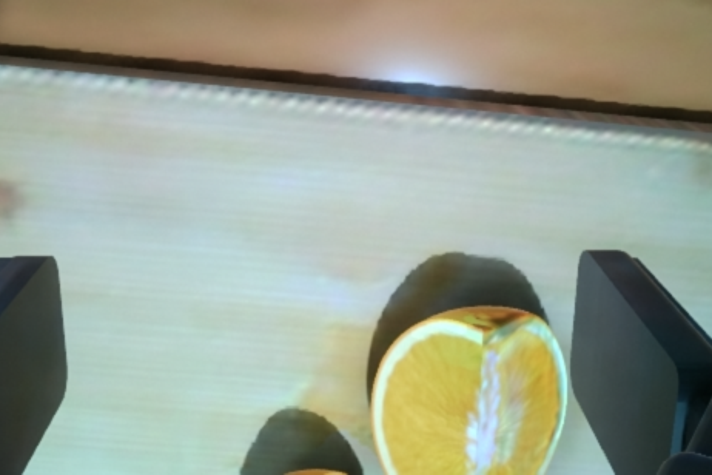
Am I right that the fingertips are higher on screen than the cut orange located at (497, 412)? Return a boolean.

True.

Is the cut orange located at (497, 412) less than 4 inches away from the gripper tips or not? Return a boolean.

false

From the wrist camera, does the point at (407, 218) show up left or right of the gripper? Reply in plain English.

In this image, the point at (407, 218) sits on the gripper's right.

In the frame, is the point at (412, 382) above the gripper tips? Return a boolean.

False.

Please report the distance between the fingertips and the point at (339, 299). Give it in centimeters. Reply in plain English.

The straight-line distance between the gripper tips and the point at (339, 299) is 16.3 centimeters.

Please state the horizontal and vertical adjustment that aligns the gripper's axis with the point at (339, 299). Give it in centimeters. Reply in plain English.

Aligning the claw with the point at (339, 299) in the gripper's own frame takes 0.5 centimeters right and 6.5 centimeters down.

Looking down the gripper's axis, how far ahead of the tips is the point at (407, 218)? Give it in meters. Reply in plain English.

In the pointing direction, the distance still to close between the jaws and the point at (407, 218) is 0.149 meters.

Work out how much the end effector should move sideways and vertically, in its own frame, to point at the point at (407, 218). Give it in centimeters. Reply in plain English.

Aligning the claw with the point at (407, 218) in the gripper frame takes 2.7 centimeters right and 3.7 centimeters down.

